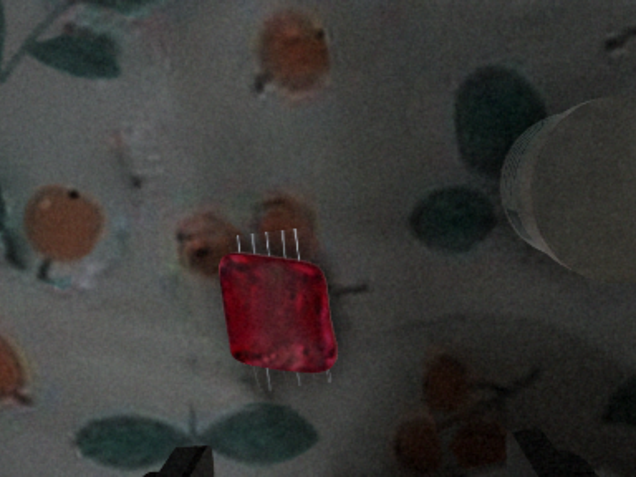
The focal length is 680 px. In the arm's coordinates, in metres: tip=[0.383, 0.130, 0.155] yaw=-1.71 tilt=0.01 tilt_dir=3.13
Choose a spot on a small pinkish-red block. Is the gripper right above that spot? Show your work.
Small pinkish-red block: pixel (274, 282)
Spot straight below the gripper: (360, 362)
Gap right in the picture ≈ -0.027 m
Gap up in the picture ≈ 0.032 m
Picture right, in the arm's axes = (cos(yaw), sin(yaw)) = (cos(-1.71), sin(-1.71)) = (-0.139, -0.990)
Picture up, in the arm's axes = (-sin(yaw), cos(yaw)) = (0.990, -0.139)
Move = gap right × picture right + gap up × picture up = -0.027 × (-0.139, -0.990) + 0.032 × (0.990, -0.139) = (0.035, 0.022) m
New position = tip + move = (0.383, 0.130) + (0.035, 0.022) = (0.418, 0.152) m
Distance to move = √(0.035² + 0.022²) = 0.041 m
Lined up (within 0.02 m)? 0.041 ≥ 0.02, so no
